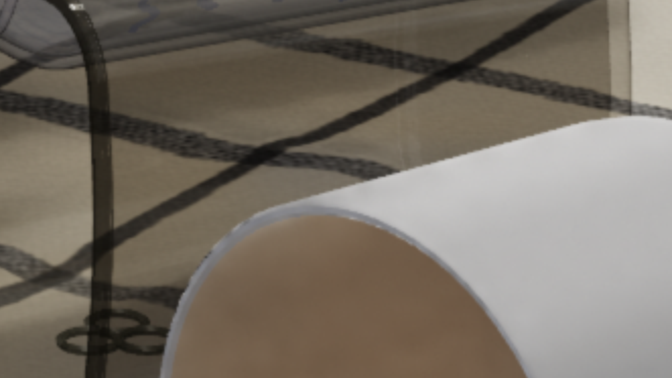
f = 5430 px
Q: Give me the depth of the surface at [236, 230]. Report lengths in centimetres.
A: 62.1 cm
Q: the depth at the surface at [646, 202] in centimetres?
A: 61.9 cm
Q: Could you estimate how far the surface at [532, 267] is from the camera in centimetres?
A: 60.2 cm
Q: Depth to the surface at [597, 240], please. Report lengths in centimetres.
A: 61.0 cm
